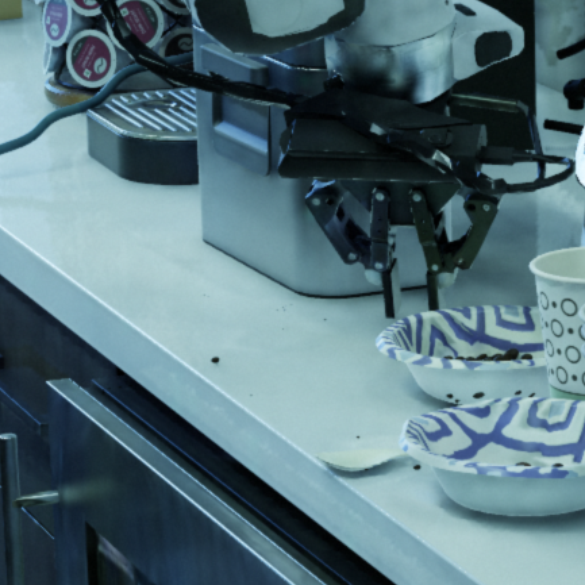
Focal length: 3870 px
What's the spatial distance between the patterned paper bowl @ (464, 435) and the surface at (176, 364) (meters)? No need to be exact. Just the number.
0.3
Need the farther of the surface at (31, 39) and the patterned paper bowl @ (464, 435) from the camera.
surface at (31, 39)
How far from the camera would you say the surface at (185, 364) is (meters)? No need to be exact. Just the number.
2.6
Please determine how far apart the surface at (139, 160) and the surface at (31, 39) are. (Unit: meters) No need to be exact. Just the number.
0.7
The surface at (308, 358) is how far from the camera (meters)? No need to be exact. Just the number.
2.6
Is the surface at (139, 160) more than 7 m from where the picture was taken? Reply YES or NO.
NO
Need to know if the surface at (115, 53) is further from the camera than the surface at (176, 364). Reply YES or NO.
YES
